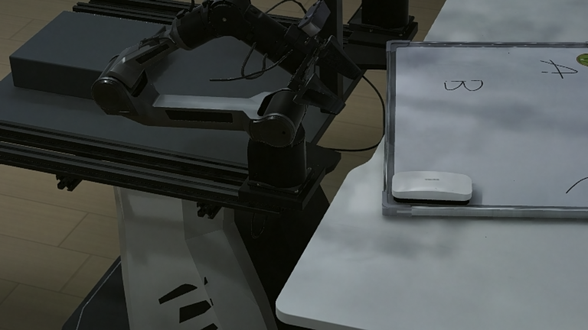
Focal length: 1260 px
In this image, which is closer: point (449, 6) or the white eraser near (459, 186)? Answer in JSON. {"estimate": "white eraser near (459, 186)"}
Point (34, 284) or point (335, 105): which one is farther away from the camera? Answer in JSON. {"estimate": "point (34, 284)"}
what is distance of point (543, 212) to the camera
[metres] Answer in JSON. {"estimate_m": 2.02}
